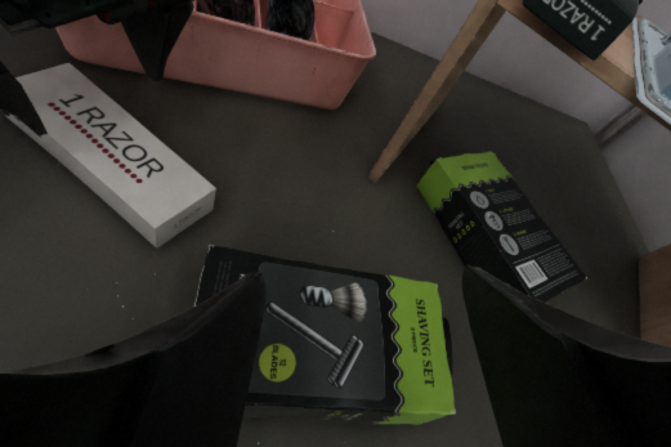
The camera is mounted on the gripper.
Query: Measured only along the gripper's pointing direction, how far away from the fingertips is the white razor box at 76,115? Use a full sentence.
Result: For the fingertips to be even with the white razor box at 76,115, the arm must advance 16.8 cm.
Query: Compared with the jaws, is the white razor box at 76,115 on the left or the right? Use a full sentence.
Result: The side of the gripper that the white razor box at 76,115 is on is the left.
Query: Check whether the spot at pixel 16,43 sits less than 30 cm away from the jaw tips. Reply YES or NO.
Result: NO
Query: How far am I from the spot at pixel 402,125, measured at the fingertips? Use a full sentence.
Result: Measured at the fingertips, my distance to the spot at pixel 402,125 is 24.0 cm.
